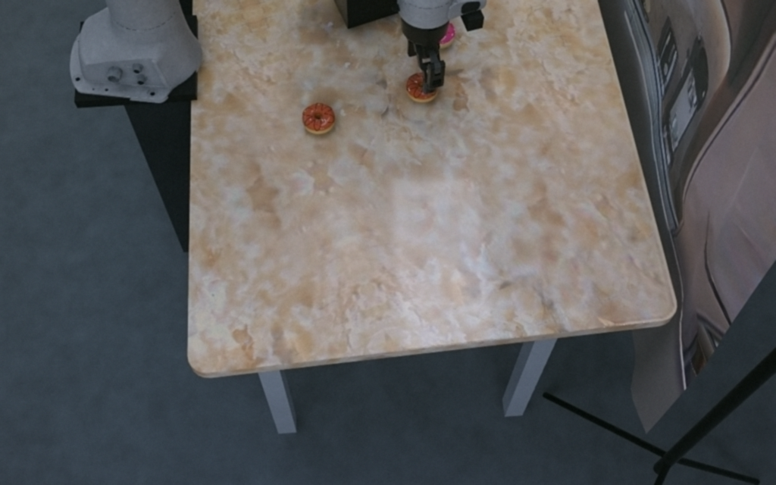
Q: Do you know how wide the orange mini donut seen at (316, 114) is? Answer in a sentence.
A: For the orange mini donut seen at (316, 114), the width is 0.05 metres.
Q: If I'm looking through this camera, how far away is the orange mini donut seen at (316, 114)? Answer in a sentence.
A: In camera coordinates, the orange mini donut seen at (316, 114) has a depth of 1.62 metres.
